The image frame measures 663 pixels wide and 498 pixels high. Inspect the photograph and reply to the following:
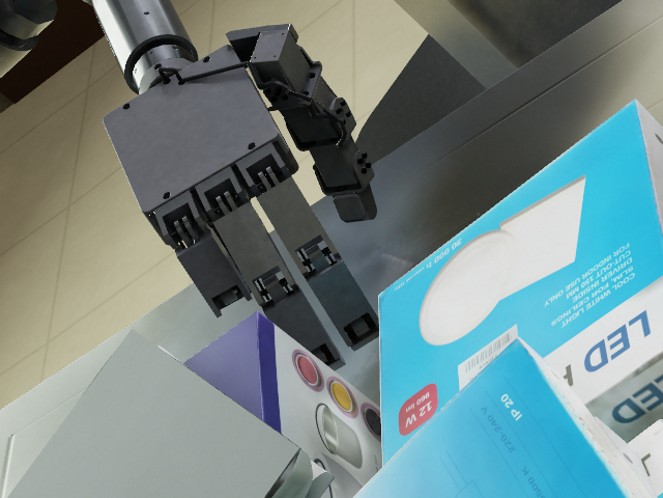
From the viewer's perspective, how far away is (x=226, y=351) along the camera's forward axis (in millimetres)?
1032

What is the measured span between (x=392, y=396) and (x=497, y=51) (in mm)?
723

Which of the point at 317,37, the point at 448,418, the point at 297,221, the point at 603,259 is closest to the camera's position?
the point at 448,418

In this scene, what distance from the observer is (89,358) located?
4.858 ft

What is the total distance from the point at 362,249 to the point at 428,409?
1.254ft

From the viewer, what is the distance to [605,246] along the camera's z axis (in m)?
0.897

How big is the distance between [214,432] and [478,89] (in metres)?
0.957

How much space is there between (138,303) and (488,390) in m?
2.205

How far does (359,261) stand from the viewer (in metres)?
1.295

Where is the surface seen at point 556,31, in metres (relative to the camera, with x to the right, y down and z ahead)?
(0.192, -0.185, 1.637)

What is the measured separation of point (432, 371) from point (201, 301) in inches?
19.24

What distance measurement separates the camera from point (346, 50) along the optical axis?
298.2 centimetres

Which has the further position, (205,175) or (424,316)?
(205,175)

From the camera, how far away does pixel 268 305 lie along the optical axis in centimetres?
113.3

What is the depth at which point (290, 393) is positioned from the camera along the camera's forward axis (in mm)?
1011

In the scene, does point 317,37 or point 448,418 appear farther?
point 317,37

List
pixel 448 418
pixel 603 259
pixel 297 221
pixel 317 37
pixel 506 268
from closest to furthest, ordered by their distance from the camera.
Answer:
pixel 448 418 < pixel 603 259 < pixel 506 268 < pixel 297 221 < pixel 317 37

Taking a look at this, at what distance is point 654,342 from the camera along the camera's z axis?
0.828 meters

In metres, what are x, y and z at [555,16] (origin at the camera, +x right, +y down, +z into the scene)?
(0.190, -0.197, 1.633)

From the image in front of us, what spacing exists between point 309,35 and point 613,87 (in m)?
1.916

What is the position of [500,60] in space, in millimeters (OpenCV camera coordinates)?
(145, -162, 1653)

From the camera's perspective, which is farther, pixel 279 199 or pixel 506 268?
pixel 279 199

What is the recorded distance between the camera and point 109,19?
127.8 centimetres
